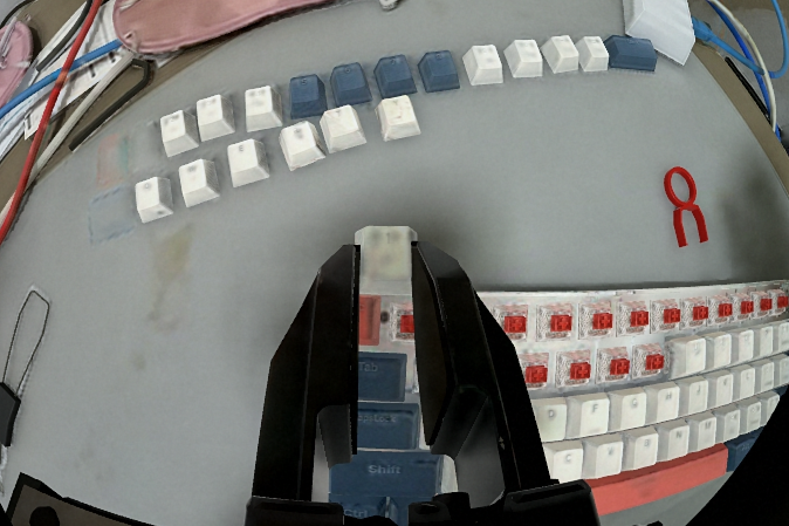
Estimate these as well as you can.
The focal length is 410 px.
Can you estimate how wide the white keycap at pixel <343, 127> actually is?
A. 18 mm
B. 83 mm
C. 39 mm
A.
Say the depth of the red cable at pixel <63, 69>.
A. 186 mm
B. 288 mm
A.
